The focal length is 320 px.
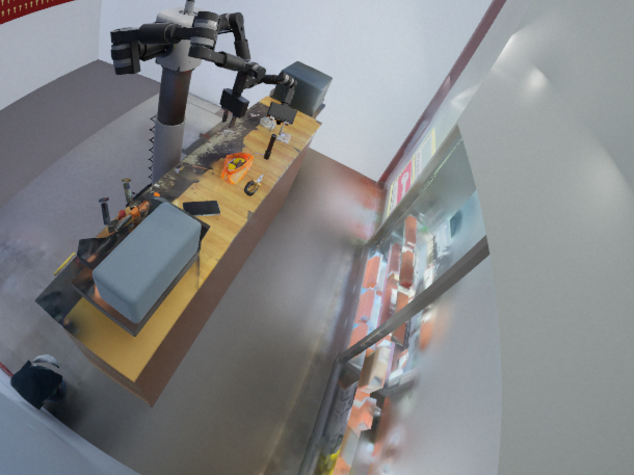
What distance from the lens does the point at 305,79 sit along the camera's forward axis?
6.513 feet

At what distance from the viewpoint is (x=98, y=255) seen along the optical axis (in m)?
0.866

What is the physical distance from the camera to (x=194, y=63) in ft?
4.343

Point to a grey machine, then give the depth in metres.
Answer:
(163, 243), 0.874 metres

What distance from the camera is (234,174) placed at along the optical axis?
4.624 feet

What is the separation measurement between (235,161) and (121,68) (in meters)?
0.709

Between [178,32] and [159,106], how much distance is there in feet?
2.427

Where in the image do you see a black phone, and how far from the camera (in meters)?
[206,211], 1.268 meters

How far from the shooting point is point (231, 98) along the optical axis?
126.5 cm

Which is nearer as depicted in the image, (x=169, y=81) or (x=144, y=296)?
(x=144, y=296)

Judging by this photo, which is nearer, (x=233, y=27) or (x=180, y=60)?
(x=180, y=60)

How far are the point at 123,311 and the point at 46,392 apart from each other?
89.4 cm

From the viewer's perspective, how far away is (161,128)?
1543mm

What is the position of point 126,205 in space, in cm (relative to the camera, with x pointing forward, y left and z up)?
(203.2, 137.2, 22.1)

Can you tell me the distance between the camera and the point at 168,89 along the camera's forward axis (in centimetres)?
138.0

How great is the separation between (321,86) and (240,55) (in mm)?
607

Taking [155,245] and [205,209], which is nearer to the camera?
[155,245]

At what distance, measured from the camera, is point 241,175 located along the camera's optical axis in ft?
4.812

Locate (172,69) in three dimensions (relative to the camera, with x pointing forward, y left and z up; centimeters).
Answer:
(126.8, 67.8, 79.5)
